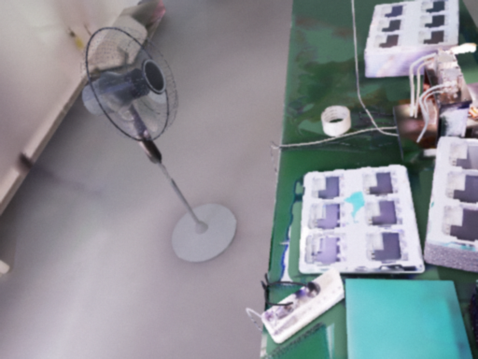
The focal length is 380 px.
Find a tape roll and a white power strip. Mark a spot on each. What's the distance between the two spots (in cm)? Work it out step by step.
Tape roll: at (335, 127), depth ≈ 119.8 cm
White power strip: at (274, 317), depth ≈ 84.3 cm
Gap in the image plane ≈ 52.1 cm
Depth gap = 119.8 - 84.3 = 35.5 cm
Distance = √(gap in the image plane² + depth gap²) = √(52.1² + 35.5²) = 63.0 cm
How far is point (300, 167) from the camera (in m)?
1.18
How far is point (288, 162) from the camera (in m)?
1.21
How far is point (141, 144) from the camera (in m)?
1.59
